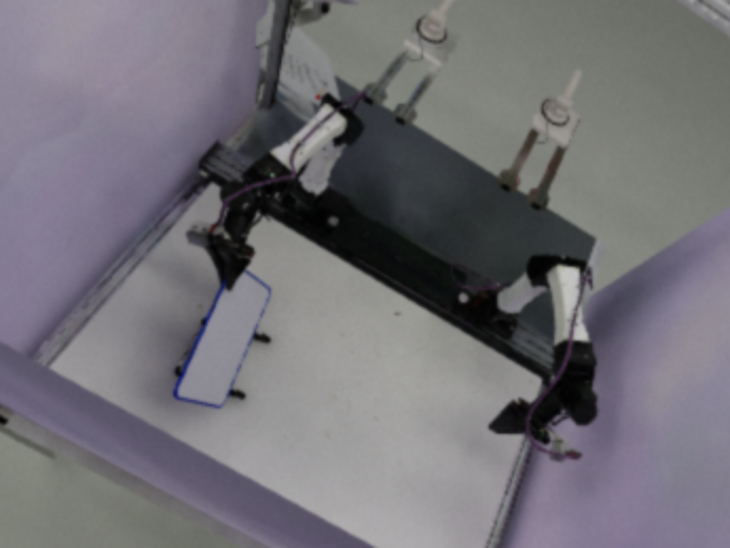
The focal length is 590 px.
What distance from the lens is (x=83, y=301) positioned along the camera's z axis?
1550 mm

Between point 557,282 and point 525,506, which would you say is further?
point 525,506

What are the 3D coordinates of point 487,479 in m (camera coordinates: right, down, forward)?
(0.331, 0.544, 1.546)

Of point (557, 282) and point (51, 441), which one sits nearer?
point (557, 282)

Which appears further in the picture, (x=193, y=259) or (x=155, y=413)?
(x=193, y=259)

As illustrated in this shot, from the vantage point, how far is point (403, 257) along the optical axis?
5.741 ft

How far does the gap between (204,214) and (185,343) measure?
14.13 inches

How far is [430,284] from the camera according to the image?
1.74 m

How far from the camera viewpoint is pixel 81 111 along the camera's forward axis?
1.08 m

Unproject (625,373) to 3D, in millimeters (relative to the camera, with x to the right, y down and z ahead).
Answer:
(640, 244, 1378)

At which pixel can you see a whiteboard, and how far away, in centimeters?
(197, 377), 130.7 centimeters

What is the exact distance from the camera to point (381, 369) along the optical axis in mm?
1601

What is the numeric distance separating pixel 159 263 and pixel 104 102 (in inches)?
21.01

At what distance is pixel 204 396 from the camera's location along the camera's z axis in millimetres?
1351

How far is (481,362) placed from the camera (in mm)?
1674

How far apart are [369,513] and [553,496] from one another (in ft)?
1.47

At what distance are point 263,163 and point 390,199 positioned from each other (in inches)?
24.45

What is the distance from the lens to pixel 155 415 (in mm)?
1439
